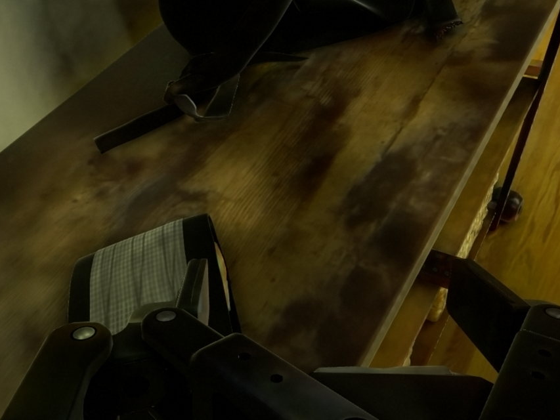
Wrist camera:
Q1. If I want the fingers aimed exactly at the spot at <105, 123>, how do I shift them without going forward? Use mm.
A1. Left 153 millimeters, then up 34 millimeters

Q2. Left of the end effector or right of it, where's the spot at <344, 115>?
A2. Right

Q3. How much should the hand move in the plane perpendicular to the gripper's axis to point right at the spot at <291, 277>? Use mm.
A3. Left 6 millimeters, then down 37 millimeters

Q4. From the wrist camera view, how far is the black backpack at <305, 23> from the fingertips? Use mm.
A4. 265 millimeters

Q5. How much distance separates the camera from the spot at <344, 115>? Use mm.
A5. 322 millimeters

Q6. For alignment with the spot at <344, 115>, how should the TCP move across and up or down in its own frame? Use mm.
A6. Right 41 millimeters, then up 45 millimeters

